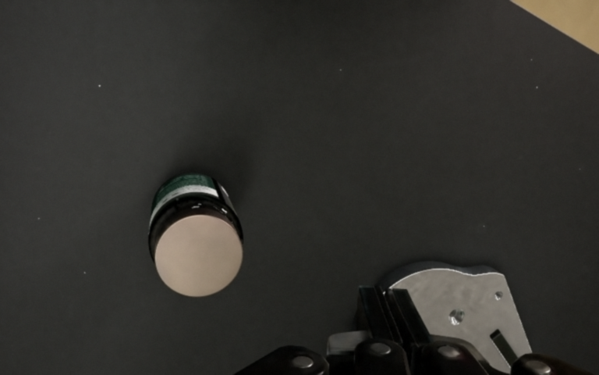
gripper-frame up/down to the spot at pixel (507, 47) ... Up by 4 inches
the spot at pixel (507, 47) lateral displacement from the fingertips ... Right by 6 inches
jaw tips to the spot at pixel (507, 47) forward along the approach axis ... 13 inches
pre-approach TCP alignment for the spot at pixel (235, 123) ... Left by 3 inches and up by 1 inch
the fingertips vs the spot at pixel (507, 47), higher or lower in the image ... Lower
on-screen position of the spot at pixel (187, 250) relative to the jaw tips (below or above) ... Above
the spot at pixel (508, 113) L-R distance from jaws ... Right by 7 inches
